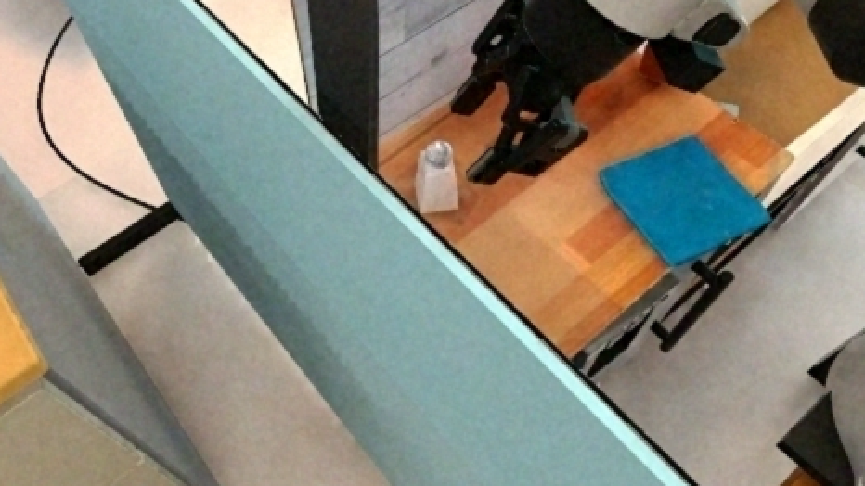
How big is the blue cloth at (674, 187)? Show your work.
Physical size ≈ 10.5 cm
Edge pixels: (644, 152), (722, 244)
Size in the image = √((722 - 644)² + (244 - 152)²) = 121 px
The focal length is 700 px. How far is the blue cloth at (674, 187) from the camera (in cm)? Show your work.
Depth = focal length × physical size / size in the image = 700 × 10.5 / 121 = 60.7 cm
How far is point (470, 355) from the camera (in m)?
0.428
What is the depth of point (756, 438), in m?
0.997
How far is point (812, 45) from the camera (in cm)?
81.0
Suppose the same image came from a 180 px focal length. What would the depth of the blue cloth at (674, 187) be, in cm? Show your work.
Depth = focal length × physical size / size in the image = 180 × 10.5 / 121 = 15.6 cm
